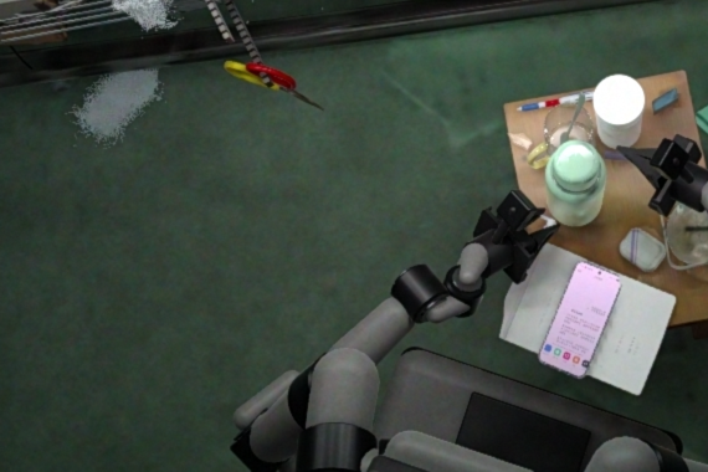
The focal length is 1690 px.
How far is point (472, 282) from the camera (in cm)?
227.6
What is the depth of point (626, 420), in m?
2.68
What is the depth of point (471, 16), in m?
2.98
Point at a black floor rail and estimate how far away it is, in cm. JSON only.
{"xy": [460, 18], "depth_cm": 297.5}
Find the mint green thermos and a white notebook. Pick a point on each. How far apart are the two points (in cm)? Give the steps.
Mint green thermos: at (586, 201), depth ≈ 228.5 cm
White notebook: at (624, 359), depth ≈ 239.9 cm
Offset across the image ≈ 23.8 cm
Depth offset = 239.9 − 228.5 = 11.4 cm
Total distance = √(offset across the image² + depth offset²) = √(23.8² + 11.4²) = 26.4 cm
